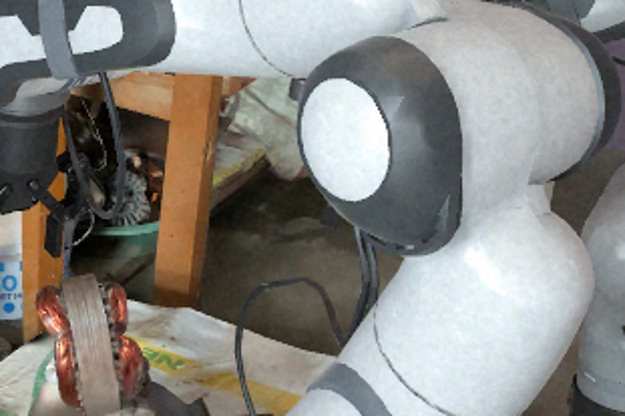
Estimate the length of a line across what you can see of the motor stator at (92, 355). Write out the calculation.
Actual size ≈ 14.7 cm
Endpoints: (66, 279), (112, 413)
Size in the image = sqrt((112 - 66)^2 + (413 - 279)^2) = 142 px
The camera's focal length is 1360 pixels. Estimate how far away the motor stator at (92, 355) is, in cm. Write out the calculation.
Depth = focal length * actual size / size in the image = 1360 * 14.7 / 142 = 140.8 cm
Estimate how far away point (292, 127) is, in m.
2.909
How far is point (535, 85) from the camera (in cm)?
76.4
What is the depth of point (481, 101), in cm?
73.5
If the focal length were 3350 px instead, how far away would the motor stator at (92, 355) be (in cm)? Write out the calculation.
Depth = focal length * actual size / size in the image = 3350 * 14.7 / 142 = 346.8 cm
